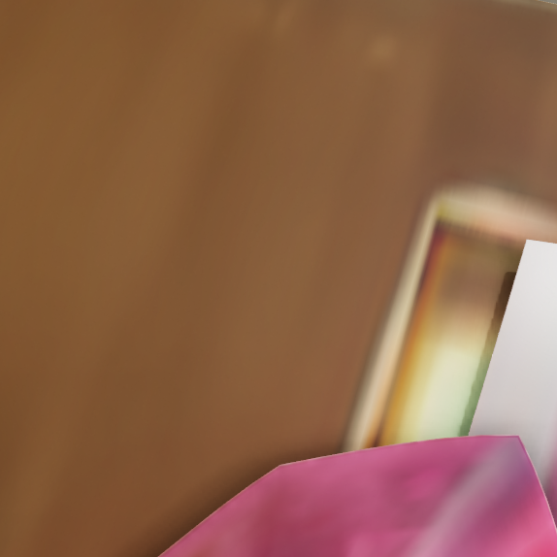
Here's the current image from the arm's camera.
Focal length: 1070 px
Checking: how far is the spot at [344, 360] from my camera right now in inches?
6 in
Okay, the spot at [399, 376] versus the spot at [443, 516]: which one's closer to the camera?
the spot at [443, 516]
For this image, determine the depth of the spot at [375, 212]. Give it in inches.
6 in
